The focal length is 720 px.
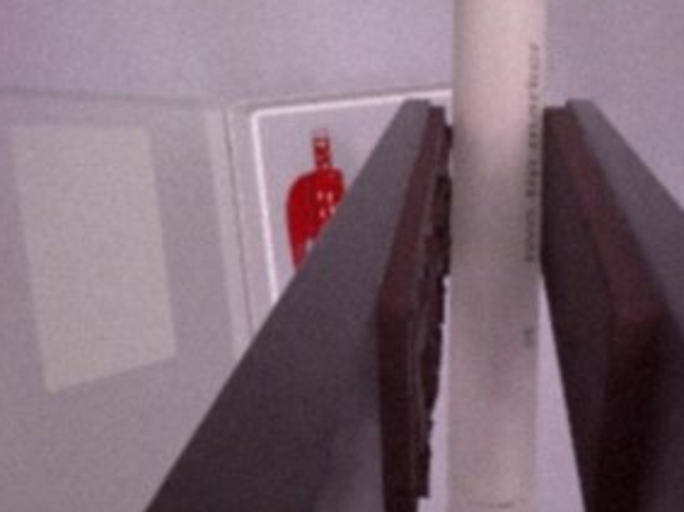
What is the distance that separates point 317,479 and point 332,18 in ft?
0.623

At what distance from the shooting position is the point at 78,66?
219mm

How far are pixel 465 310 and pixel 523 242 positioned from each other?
0.011 metres

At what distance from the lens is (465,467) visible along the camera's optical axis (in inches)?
3.63

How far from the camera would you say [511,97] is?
8.7cm

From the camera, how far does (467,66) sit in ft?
0.290

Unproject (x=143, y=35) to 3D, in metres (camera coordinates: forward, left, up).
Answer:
(0.214, 0.055, 0.063)

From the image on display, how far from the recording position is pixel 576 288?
0.057 m

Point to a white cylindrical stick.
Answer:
(506, 375)

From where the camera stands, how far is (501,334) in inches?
3.50

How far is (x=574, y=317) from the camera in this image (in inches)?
2.31

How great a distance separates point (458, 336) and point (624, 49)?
134 mm

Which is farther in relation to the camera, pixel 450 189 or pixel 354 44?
pixel 354 44

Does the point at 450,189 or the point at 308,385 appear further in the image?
the point at 450,189

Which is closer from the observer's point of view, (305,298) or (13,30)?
(305,298)

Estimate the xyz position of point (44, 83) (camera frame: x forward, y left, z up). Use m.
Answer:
(0.221, 0.084, 0.050)

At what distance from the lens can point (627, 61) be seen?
0.622 feet
